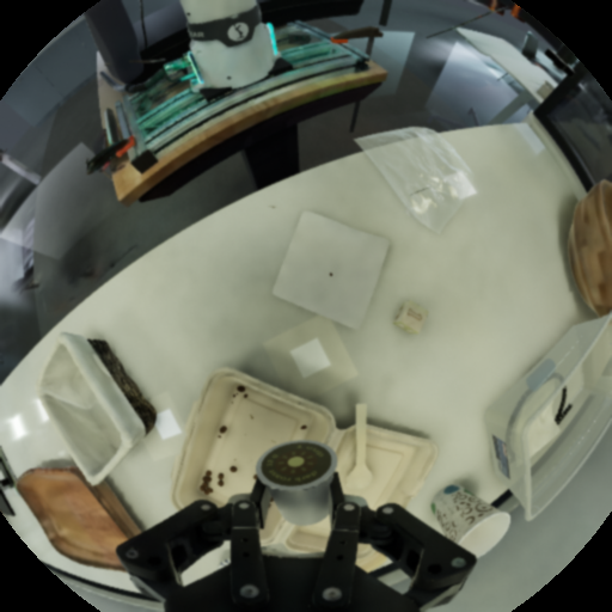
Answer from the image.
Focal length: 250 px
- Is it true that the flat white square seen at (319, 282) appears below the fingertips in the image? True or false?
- False.
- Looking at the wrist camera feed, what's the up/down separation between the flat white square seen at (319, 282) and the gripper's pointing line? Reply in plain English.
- Jog 17 cm up.
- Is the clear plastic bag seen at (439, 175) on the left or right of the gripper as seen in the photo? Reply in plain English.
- Right!
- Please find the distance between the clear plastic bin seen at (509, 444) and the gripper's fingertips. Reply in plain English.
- That's about 30 cm.
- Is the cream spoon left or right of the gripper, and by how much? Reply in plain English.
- 8 cm right to line up with the cream spoon.
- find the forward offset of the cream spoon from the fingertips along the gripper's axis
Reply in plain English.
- 15 cm along the approach axis.
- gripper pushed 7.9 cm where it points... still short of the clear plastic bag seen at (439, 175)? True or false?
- true
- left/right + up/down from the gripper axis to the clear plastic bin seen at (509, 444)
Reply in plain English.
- In gripper coordinates, pointing the fingers straight at the clear plastic bin seen at (509, 444) calls for a shift of 28 cm right and 6 cm down.
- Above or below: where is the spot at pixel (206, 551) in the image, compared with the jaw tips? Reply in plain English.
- The spot at pixel (206, 551) appears below the jaw tips in the image.
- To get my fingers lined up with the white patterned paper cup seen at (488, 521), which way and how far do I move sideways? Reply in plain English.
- 27 cm right or so.
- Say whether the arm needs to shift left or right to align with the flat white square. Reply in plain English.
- From what I can see, right.
